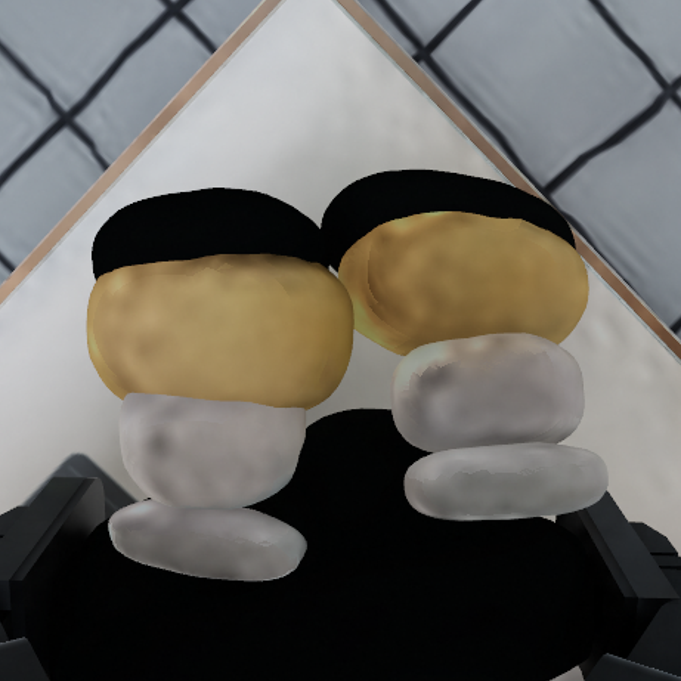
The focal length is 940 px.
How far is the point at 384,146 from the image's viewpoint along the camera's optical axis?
0.183m

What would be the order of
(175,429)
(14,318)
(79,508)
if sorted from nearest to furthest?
(175,429), (79,508), (14,318)

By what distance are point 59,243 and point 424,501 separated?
0.337 feet

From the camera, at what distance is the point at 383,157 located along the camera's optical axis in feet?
0.603

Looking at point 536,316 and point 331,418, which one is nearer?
point 536,316

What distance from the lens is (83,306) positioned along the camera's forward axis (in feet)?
0.624

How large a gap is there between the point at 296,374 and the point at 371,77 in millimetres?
88

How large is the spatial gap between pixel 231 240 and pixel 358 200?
24 mm

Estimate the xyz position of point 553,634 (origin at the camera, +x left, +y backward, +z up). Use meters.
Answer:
(-0.027, -0.121, -0.038)

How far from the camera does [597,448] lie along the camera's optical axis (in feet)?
0.654

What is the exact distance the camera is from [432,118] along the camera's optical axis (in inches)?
7.17

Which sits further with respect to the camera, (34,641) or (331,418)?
(331,418)

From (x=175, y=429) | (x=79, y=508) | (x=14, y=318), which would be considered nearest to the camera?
(x=175, y=429)

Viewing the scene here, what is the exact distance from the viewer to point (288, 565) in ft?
0.371

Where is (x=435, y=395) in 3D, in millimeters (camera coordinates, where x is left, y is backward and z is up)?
(-12, -122, -7)

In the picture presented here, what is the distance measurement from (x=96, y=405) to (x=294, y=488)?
0.076 metres

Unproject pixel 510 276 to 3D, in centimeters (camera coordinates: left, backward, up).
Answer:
(-2.2, -12.2, 0.8)

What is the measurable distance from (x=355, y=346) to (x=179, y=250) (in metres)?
0.083

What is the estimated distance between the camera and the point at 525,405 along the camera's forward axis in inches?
4.71

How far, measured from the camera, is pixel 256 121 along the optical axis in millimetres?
182

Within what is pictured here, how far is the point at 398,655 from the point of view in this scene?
0.380 feet

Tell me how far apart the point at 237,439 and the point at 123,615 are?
30 mm

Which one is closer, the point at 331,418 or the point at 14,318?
the point at 331,418
